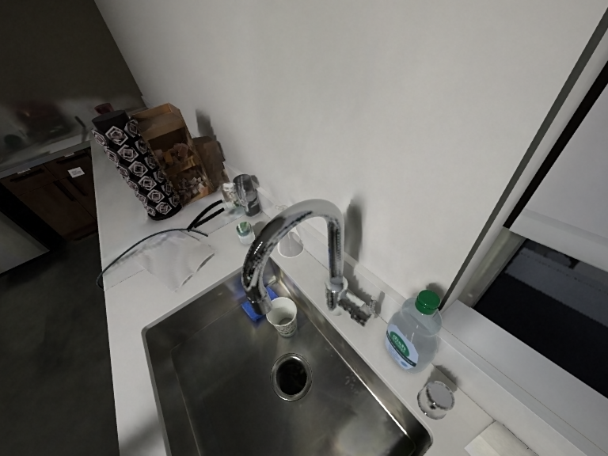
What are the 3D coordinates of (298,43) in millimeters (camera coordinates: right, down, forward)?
(-16, -296, 385)

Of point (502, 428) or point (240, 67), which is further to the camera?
point (240, 67)

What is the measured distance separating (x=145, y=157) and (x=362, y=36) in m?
0.83

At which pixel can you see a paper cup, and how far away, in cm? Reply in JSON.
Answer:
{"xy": [283, 308], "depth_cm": 73.4}

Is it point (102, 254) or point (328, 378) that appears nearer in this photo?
point (328, 378)

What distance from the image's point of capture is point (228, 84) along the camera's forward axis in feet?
2.14

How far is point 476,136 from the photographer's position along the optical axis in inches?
10.51

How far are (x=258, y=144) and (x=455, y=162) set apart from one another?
1.756ft

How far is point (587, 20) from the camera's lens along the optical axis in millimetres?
183

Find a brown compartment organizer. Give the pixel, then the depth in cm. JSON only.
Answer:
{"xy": [172, 153], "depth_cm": 89.2}

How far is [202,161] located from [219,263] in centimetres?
48.8

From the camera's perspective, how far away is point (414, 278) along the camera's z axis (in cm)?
45.6

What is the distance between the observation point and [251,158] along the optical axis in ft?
2.61

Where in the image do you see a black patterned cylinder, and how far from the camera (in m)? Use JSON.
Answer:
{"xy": [118, 138], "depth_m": 0.714}

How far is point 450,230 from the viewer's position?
1.141 ft

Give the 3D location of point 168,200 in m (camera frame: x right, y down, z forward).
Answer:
(-0.578, -0.115, 0.935)

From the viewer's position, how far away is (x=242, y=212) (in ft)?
3.04

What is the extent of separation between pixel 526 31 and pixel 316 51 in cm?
25.1

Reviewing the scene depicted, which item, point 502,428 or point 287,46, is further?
point 502,428

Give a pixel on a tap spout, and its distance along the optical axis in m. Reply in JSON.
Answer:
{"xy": [259, 297], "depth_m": 0.343}

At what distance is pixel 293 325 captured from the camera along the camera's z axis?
27.10 inches

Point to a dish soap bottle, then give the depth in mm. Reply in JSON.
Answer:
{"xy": [413, 325], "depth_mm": 402}

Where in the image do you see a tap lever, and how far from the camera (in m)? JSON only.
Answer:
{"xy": [364, 319], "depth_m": 0.511}
